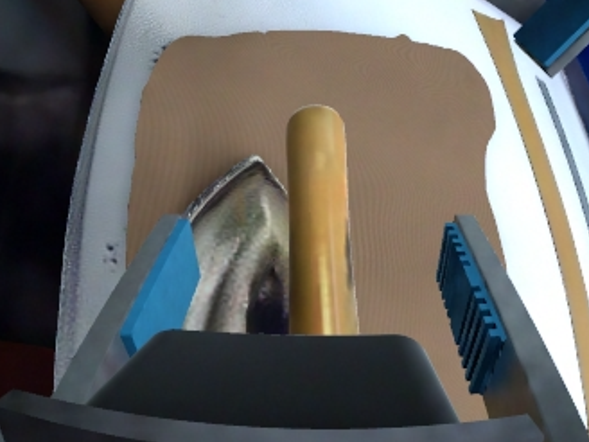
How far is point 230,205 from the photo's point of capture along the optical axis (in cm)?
25.4

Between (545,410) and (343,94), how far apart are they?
0.34 m

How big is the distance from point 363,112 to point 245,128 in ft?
0.39

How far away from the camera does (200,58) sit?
12.33 inches

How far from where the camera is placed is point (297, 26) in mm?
388

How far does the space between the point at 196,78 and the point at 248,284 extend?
6.62 inches

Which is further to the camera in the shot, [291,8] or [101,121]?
[291,8]

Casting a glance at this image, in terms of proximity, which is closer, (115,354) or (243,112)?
(115,354)

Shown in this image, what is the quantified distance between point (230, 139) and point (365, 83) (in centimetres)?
16.0

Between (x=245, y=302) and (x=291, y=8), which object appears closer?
(x=245, y=302)

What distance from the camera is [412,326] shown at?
31.3 centimetres

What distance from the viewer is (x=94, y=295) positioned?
0.23 metres

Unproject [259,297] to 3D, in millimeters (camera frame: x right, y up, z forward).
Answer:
(-18, -39, 218)

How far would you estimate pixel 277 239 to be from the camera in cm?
25.0

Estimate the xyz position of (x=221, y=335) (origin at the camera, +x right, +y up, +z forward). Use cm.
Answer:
(-0.6, -0.9, 3.3)

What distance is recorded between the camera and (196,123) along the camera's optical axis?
29.7 centimetres

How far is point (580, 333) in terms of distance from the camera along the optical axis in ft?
1.41
